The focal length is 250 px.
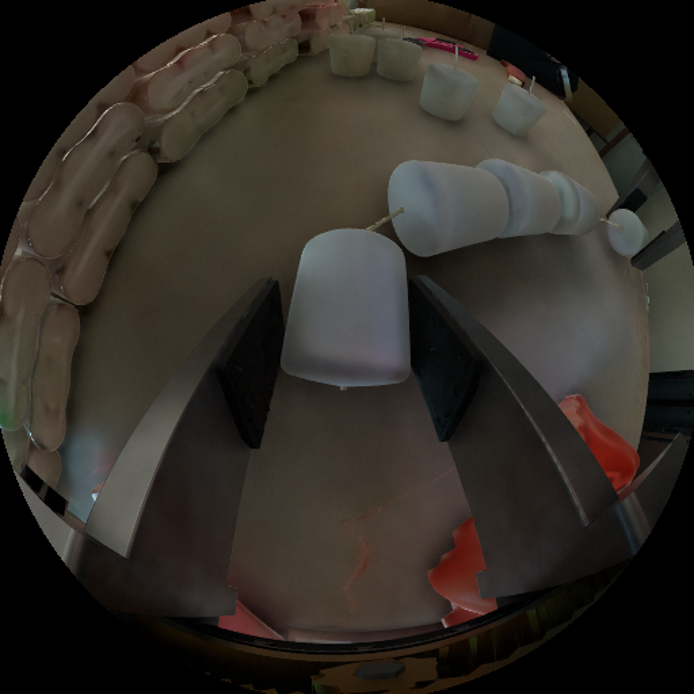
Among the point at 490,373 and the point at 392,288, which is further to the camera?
the point at 392,288

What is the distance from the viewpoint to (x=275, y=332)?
68 millimetres

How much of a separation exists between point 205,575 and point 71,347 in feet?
0.541

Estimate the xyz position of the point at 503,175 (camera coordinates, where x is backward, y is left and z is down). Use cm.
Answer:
(-6.8, -6.4, -7.0)

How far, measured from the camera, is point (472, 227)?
71 mm

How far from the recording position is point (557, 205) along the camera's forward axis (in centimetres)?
7.1

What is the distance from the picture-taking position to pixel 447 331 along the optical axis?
4.7cm

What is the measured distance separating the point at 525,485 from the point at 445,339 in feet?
0.105

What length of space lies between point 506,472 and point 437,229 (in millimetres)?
70

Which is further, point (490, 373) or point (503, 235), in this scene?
point (503, 235)

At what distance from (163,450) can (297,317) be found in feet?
0.148

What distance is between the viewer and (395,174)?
0.246ft

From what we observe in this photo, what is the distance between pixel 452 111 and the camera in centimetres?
10.3

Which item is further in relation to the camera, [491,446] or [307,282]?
[307,282]

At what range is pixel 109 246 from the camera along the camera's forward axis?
8.7 centimetres

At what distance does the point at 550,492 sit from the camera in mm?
18

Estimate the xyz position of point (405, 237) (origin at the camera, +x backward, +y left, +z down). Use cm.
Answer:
(-8.7, -2.3, -4.3)
